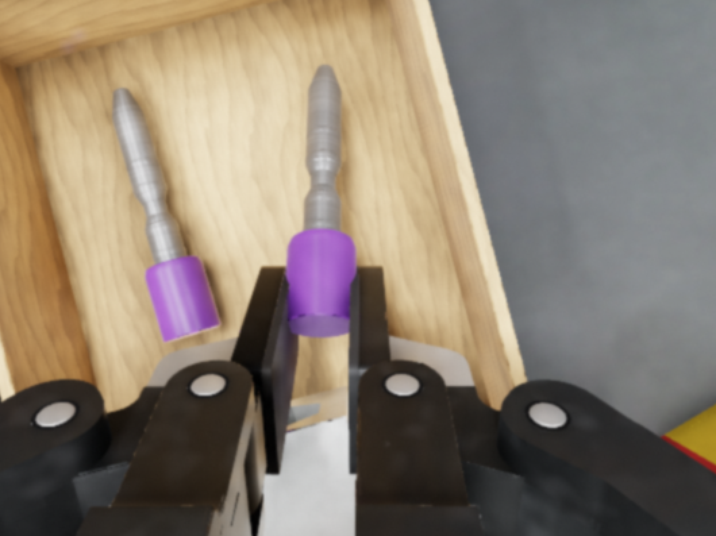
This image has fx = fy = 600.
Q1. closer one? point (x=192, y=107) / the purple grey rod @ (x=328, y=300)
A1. purple grey rod @ (x=328, y=300)

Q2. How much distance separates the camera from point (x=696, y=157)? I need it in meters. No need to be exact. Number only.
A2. 0.16

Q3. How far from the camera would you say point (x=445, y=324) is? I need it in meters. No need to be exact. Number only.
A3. 0.15

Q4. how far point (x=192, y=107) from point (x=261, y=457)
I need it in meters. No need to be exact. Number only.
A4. 0.10

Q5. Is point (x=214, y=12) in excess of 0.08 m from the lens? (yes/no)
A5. yes

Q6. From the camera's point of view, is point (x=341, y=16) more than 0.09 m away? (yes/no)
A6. yes

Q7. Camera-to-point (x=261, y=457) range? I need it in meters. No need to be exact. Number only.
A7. 0.09

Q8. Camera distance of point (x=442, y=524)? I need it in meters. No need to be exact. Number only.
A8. 0.06

